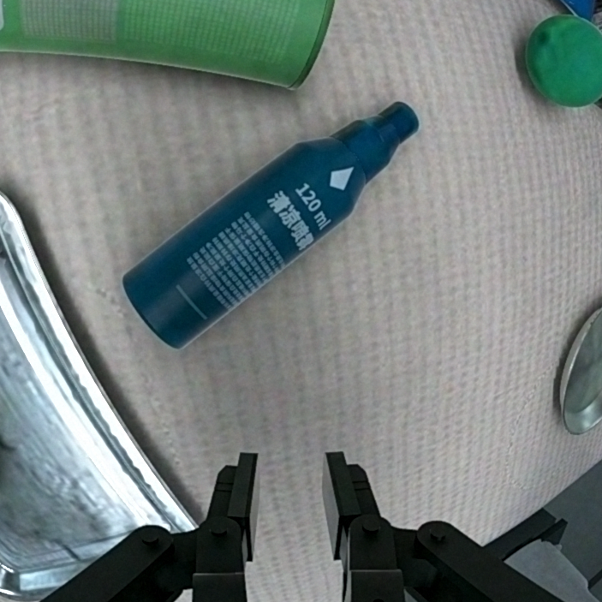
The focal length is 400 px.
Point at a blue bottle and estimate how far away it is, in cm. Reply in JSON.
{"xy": [178, 269], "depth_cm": 15.4}
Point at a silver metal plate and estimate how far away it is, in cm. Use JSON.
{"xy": [599, 374], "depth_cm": 30.3}
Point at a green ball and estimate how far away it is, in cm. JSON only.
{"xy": [554, 59], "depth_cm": 19.2}
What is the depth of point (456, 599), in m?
0.075
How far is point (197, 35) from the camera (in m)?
0.132
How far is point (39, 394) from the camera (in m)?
0.179
